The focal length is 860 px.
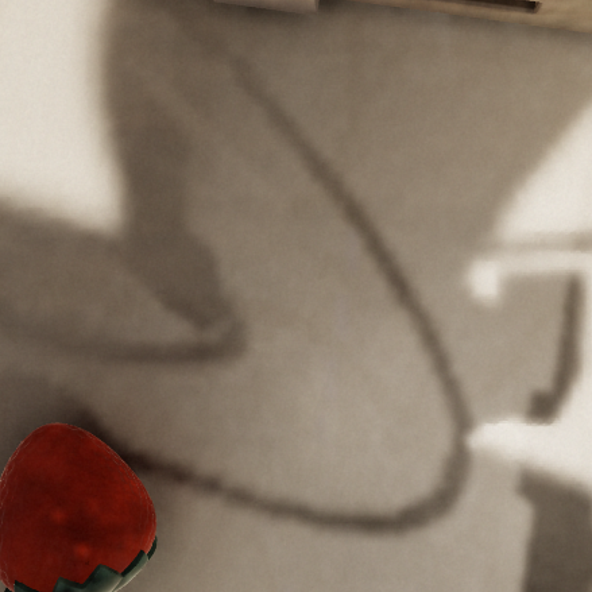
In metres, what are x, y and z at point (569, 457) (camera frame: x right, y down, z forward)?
(0.081, 0.048, 0.249)

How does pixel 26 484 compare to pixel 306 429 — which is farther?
pixel 306 429

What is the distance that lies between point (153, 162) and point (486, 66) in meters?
0.100

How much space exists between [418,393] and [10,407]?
0.122 meters

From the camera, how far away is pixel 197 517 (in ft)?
0.843

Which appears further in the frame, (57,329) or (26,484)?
(57,329)

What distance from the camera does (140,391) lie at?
0.257 metres

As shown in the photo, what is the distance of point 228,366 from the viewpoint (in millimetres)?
255

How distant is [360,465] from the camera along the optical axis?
253 mm

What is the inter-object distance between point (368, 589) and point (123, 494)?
3.14 inches

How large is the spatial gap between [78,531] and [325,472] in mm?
73

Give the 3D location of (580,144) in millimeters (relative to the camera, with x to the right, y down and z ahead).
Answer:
(82, -43, 247)

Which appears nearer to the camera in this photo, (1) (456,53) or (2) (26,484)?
(2) (26,484)

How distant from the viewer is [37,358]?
0.259m

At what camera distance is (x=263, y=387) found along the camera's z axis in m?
0.255

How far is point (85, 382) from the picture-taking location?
10.18 inches

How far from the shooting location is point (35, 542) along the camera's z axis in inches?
8.61

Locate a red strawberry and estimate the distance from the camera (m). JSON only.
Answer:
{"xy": [103, 526], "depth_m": 0.223}
